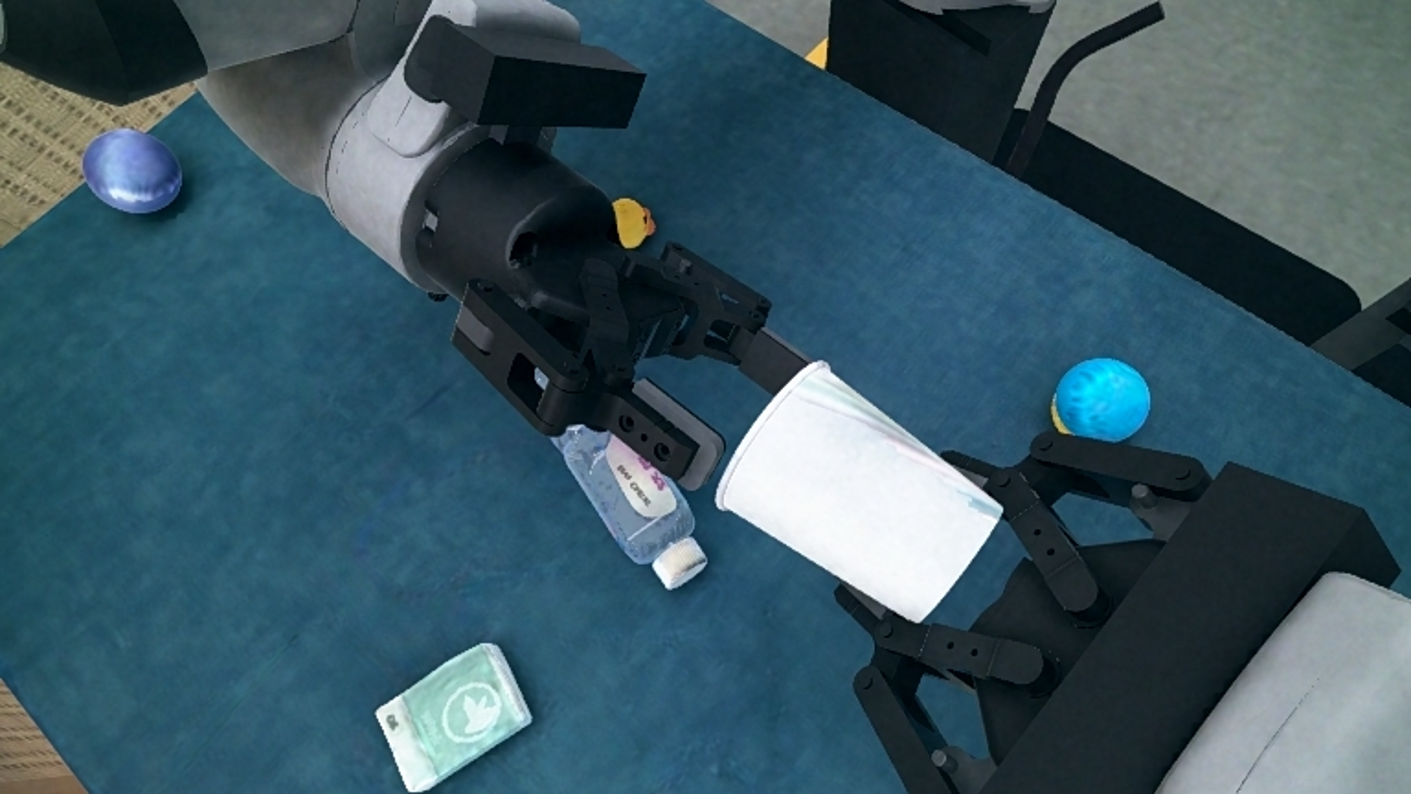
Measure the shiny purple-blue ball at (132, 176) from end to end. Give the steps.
Physical span ≈ 6.0 cm
Endpoints: (132, 130), (132, 212)
Apparent span = 212 - 130 = 82 px
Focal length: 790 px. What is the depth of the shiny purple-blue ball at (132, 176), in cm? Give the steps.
Distance = focal length × physical span / apparent span = 790 × 6.0 / 82 = 57.8 cm
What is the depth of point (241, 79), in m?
0.34
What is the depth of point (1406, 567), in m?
0.47
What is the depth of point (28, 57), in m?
0.25
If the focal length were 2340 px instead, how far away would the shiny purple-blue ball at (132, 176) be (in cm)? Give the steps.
Distance = focal length × physical span / apparent span = 2340 × 6.0 / 82 = 171.2 cm
